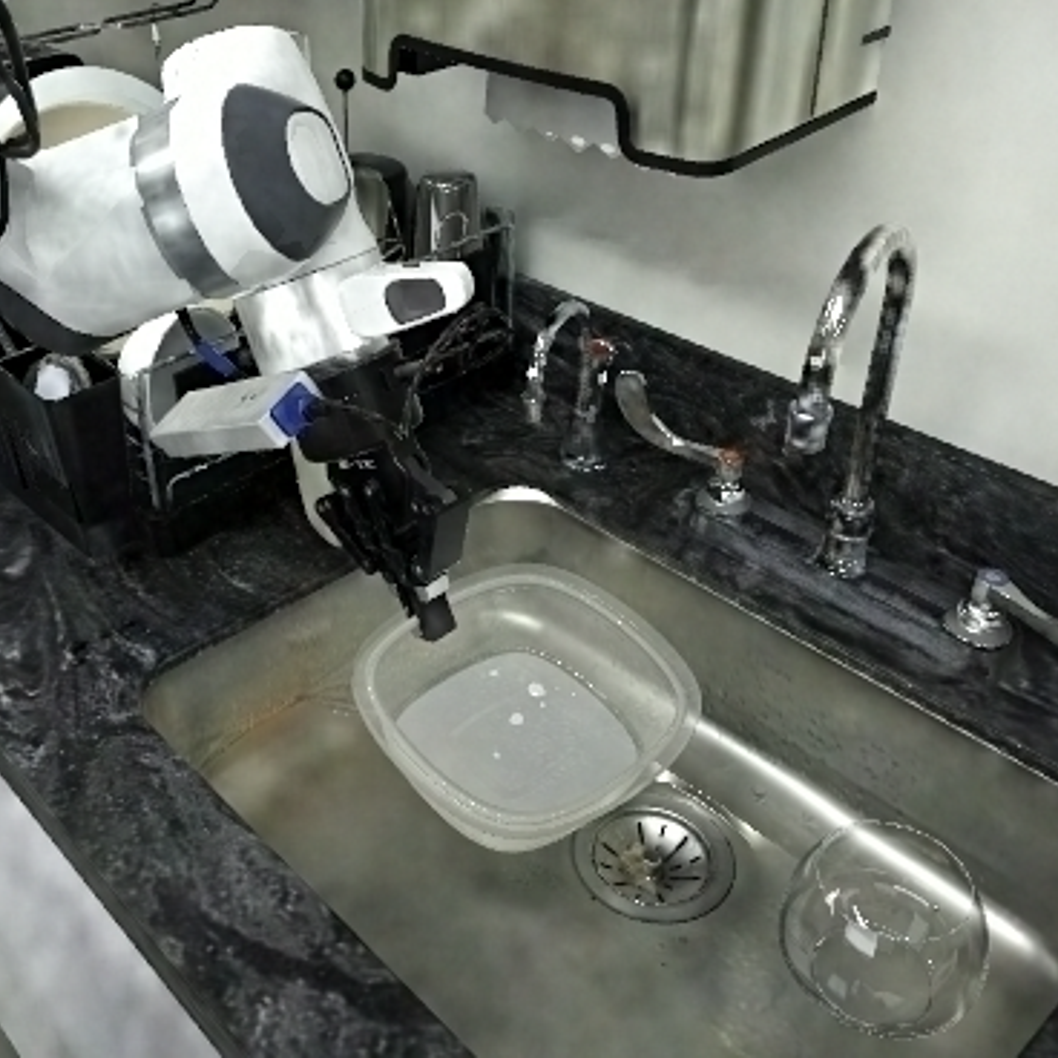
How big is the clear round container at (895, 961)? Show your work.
True size ~ 12.9 cm
Edge pixels: (884, 822), (884, 1037)
Size in the image = 1037 - 822 = 215 px
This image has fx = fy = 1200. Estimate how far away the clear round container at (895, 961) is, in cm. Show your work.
Distance from the camera = focal length * true size / size in the image = 1200 * 12.9 / 215 = 72.0 cm
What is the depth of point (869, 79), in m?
0.79
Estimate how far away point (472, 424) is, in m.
1.10
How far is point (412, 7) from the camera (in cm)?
81.4
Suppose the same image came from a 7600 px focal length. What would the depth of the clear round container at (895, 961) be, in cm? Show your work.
Distance from the camera = focal length * true size / size in the image = 7600 * 12.9 / 215 = 456.0 cm
